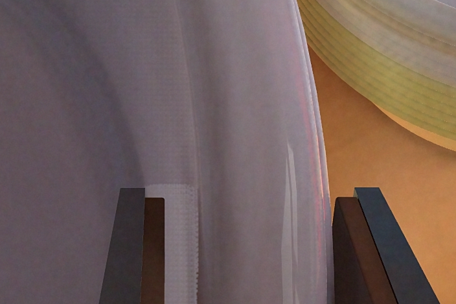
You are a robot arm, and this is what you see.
Query: Teleop check — nudging the hand 30 centimetres forward, would it still be short of the surface at 33,50? True or false?
Result: false
Query: What lateral correction lines the TCP up with the surface at 33,50, in centimeters? Digits only. Use signs: + is right.
Result: -5.5
